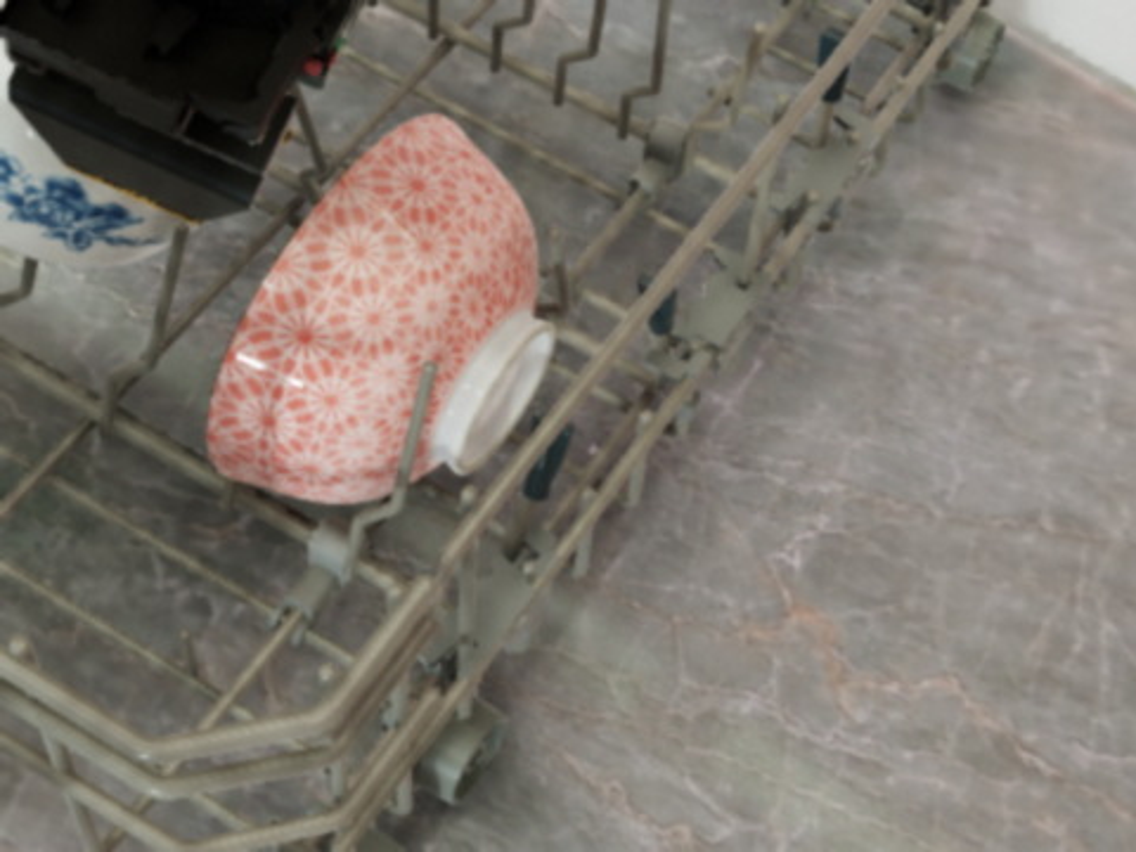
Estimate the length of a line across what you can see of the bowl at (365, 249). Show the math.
True size ~ 10.3 cm
Edge pixels: (292, 496), (504, 177)
Size in the image = sqrt((504 - 292)**2 + (496 - 177)**2) = 383 px
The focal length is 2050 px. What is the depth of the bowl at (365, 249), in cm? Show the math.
Distance from the camera = focal length * true size / size in the image = 2050 * 10.3 / 383 = 55.1 cm
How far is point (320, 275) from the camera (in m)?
0.517
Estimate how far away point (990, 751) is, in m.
0.620
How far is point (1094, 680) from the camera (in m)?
0.638
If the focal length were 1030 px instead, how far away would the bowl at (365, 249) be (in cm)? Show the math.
Distance from the camera = focal length * true size / size in the image = 1030 * 10.3 / 383 = 27.7 cm
